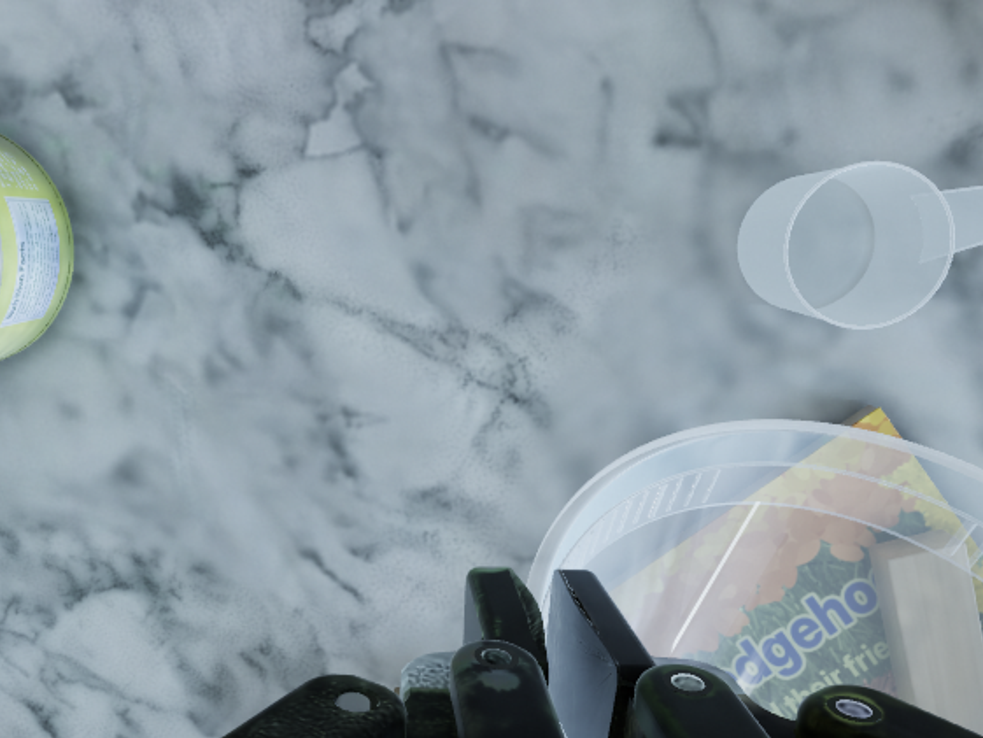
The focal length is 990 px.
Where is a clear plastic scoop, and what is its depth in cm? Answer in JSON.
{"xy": [855, 228], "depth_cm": 32.1}
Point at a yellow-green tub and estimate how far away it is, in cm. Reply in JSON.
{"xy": [7, 316], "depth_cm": 30.1}
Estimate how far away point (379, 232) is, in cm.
33.3
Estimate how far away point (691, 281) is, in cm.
32.9
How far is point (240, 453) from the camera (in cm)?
35.0
